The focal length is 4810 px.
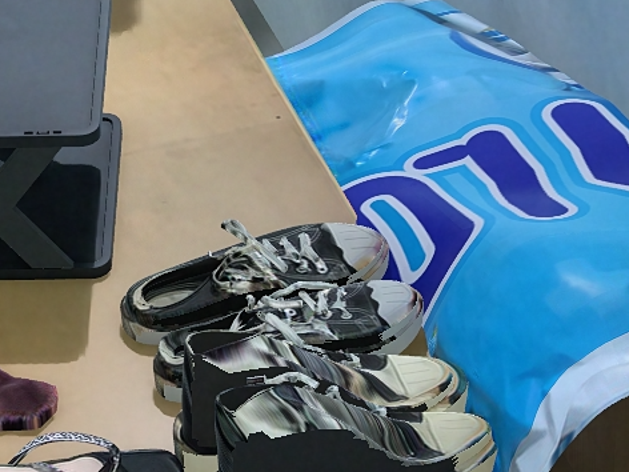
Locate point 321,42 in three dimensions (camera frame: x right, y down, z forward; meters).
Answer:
(0.008, -0.213, 5.283)

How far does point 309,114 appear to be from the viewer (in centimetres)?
503.3

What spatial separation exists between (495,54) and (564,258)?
0.58 m

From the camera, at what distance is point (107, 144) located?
4.85 m

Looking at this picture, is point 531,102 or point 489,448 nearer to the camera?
point 489,448

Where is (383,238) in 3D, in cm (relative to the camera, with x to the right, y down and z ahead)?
(6.7, 0.2, 468.4)

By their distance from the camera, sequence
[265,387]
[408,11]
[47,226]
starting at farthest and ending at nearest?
[408,11] > [47,226] > [265,387]

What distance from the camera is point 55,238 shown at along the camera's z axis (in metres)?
4.74

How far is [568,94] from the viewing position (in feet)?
16.07

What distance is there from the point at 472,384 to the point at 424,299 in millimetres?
157

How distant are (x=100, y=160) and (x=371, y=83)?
1.131 ft

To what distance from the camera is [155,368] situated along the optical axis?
455.8cm

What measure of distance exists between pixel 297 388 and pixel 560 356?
0.808 feet

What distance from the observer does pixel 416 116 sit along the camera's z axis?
489.1cm

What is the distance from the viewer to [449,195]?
4.75 metres

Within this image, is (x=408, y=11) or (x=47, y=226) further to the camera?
(x=408, y=11)

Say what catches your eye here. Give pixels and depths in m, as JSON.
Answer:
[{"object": "black high top sneaker", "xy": [268, 438], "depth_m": 4.353}]

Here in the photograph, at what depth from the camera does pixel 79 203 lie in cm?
477.7
